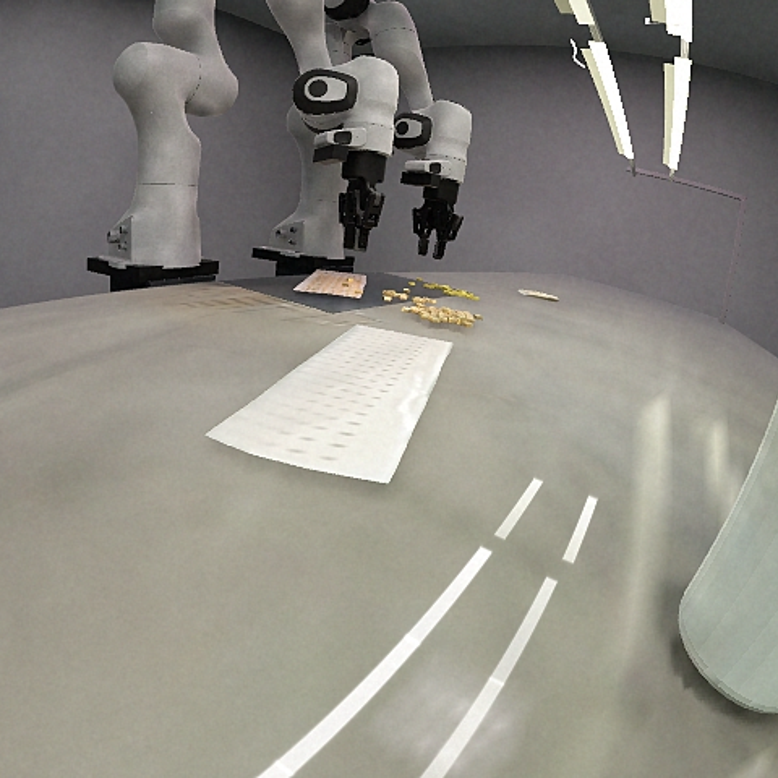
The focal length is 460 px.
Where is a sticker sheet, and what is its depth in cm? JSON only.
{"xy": [320, 289], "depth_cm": 68.7}
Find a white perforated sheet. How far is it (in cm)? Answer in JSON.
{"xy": [342, 388], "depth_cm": 30.7}
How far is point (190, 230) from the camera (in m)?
0.714
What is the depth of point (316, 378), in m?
0.319
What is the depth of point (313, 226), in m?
1.032
